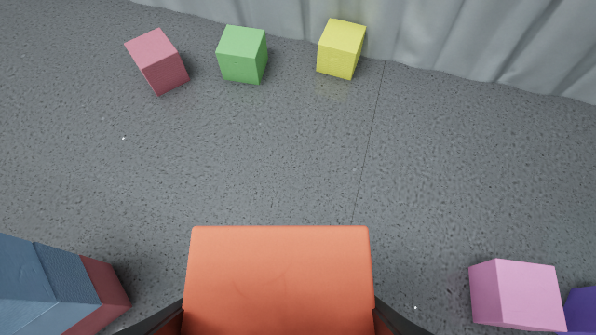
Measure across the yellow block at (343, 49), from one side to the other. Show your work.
Physical size ~ 6.0 cm
Edge pixels: (318, 43), (360, 53)
Size in the image = sqrt((360 - 318)**2 + (53 - 43)**2) = 43 px
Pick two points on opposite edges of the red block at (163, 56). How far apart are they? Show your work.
Physical size ~ 5.2 cm
Edge pixels: (141, 71), (176, 49)
Size in the image = sqrt((176 - 141)**2 + (71 - 49)**2) = 41 px
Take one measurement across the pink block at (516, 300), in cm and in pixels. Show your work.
Physical size ~ 6.0 cm
Edge pixels: (513, 328), (522, 261)
Size in the image = sqrt((522 - 513)**2 + (328 - 261)**2) = 68 px
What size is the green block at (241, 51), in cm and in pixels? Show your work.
Physical size ~ 7.3 cm
Edge pixels: (237, 81), (245, 27)
Size in the image = sqrt((245 - 237)**2 + (81 - 27)**2) = 55 px
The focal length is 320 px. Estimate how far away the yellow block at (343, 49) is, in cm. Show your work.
Depth = focal length * physical size / size in the image = 320 * 6.0 / 43 = 44.7 cm
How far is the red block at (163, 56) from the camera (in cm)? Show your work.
Depth = focal length * physical size / size in the image = 320 * 5.2 / 41 = 40.6 cm
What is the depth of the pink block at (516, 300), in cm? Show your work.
Depth = focal length * physical size / size in the image = 320 * 6.0 / 68 = 28.2 cm
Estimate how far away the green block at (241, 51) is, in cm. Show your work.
Depth = focal length * physical size / size in the image = 320 * 7.3 / 55 = 42.5 cm
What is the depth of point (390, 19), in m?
0.416
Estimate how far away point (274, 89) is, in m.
0.454
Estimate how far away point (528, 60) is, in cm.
41.3
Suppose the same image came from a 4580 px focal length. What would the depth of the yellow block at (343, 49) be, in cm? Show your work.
Depth = focal length * physical size / size in the image = 4580 * 6.0 / 43 = 639.1 cm
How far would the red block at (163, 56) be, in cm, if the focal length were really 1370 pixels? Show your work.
Depth = focal length * physical size / size in the image = 1370 * 5.2 / 41 = 173.8 cm
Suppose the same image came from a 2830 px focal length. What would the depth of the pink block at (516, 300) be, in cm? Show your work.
Depth = focal length * physical size / size in the image = 2830 * 6.0 / 68 = 249.7 cm
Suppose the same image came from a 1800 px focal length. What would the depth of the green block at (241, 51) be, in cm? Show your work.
Depth = focal length * physical size / size in the image = 1800 * 7.3 / 55 = 238.9 cm
